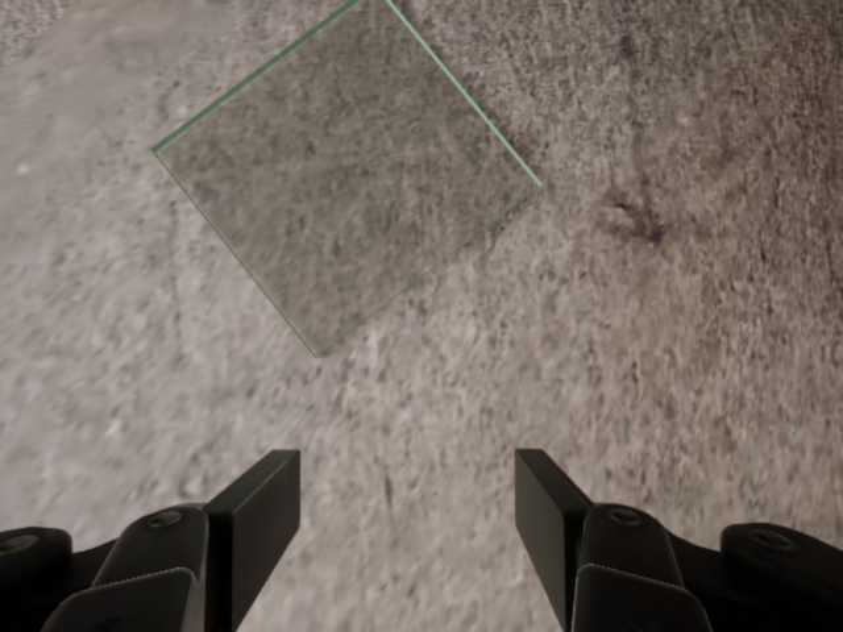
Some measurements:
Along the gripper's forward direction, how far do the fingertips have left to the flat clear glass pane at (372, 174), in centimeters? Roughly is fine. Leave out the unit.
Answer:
9
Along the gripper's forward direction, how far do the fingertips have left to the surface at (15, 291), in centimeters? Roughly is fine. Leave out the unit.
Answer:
10
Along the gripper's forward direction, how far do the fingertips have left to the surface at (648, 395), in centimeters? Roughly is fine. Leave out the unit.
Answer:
10
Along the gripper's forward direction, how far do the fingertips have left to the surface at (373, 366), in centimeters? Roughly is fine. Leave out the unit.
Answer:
10
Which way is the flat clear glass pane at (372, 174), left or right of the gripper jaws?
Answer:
left
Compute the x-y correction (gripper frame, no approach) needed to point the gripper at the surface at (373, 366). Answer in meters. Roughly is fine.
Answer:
left: 0.02 and up: 0.02
